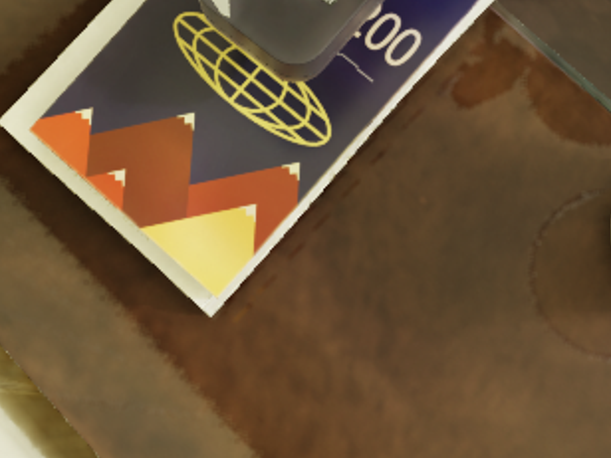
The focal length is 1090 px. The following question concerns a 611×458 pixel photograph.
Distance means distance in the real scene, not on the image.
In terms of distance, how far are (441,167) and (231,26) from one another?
0.475ft

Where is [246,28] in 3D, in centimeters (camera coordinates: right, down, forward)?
(-2.0, -7.1, 38.1)

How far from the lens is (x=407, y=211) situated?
48.8cm

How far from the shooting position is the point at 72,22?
0.504 metres

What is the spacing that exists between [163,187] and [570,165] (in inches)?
7.13

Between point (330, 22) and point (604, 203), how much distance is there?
17.2 centimetres

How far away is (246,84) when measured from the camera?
0.444 m

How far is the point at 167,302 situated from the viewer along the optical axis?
481 mm

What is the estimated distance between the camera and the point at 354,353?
478 millimetres

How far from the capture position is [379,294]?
0.482 metres

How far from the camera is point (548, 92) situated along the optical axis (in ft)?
1.632

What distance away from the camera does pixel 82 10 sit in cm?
50.5

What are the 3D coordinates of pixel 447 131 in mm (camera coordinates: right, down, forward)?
(63, -44, 494)

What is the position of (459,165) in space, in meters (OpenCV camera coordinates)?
(0.068, -0.028, 0.492)

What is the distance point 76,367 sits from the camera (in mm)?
476

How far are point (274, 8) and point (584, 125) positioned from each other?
0.177 m
